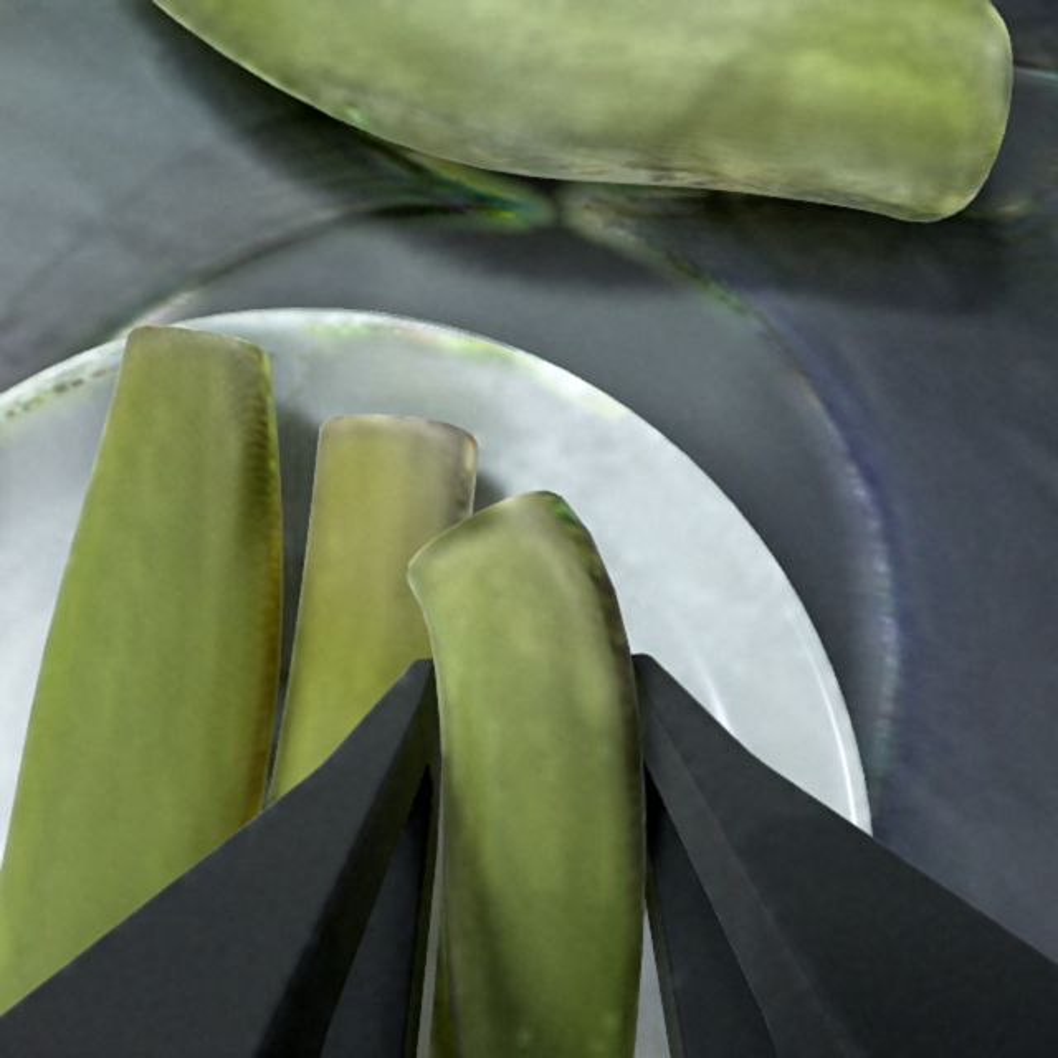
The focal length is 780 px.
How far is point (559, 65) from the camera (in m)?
0.133
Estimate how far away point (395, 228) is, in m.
0.170
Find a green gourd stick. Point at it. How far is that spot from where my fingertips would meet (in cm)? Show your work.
Where the fingertips would meet: pixel (532, 688), depth: about 11.4 cm
Green gourd stick: pixel (528, 933), depth: about 8.6 cm
Ahead = object depth - fingertip depth = 8.6 - 11.4 = -2.8 cm
Right of the fingertips: about -0.1 cm
Down from the fingertips: about 2.1 cm
Total distance = sqrt(ahead^2 + right^2 + down^2) = sqrt((-2.8)^2 + (-0.1)^2 + 2.1^2) = 3.5 cm
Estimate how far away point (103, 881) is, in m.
0.114
